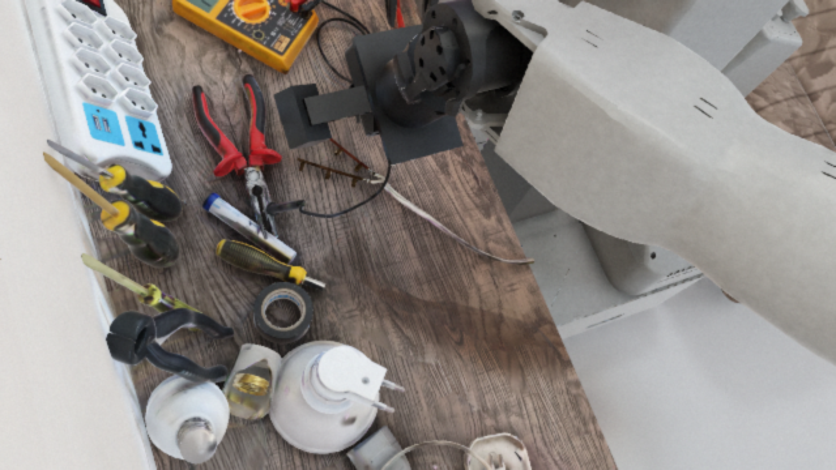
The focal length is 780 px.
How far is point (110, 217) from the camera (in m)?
0.569
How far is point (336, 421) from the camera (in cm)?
60.5
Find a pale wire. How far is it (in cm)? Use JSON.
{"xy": [401, 199], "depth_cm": 72.8}
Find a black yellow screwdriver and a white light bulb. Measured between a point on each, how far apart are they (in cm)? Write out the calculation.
Black yellow screwdriver: pixel (158, 206), depth: about 63.9 cm
White light bulb: pixel (187, 436), depth: about 53.4 cm
Gap in the image plane: about 17.0 cm
Depth gap = 63.9 - 53.4 = 10.5 cm
Distance = sqrt(gap in the image plane^2 + depth gap^2) = sqrt(17.0^2 + 10.5^2) = 20.0 cm
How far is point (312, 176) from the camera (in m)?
0.726
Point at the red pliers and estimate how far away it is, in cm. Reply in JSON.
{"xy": [204, 120], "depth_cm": 70.4}
